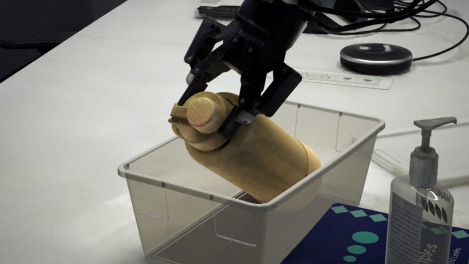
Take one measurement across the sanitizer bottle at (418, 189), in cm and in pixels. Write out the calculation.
Physical size ~ 6.1 cm
Edge pixels: (390, 188), (450, 192)
Size in pixels = sqrt((450 - 390)**2 + (192 - 188)**2) = 60 px
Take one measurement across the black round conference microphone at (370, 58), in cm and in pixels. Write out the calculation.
Physical size ~ 13.4 cm
Edge pixels: (340, 57), (411, 61)
Size in pixels = sqrt((411 - 340)**2 + (61 - 57)**2) = 71 px
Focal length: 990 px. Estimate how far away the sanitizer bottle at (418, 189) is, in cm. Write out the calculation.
Depth = focal length * physical size / size in pixels = 990 * 6.1 / 60 = 100.7 cm
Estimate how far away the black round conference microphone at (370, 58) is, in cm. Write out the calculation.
Depth = focal length * physical size / size in pixels = 990 * 13.4 / 71 = 186.8 cm
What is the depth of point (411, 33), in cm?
215.1
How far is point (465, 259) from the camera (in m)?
1.071
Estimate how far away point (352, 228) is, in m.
1.140
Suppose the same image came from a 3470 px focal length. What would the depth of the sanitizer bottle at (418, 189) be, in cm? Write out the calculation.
Depth = focal length * physical size / size in pixels = 3470 * 6.1 / 60 = 352.8 cm
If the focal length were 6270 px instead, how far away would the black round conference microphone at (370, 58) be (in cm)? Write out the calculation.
Depth = focal length * physical size / size in pixels = 6270 * 13.4 / 71 = 1183.4 cm
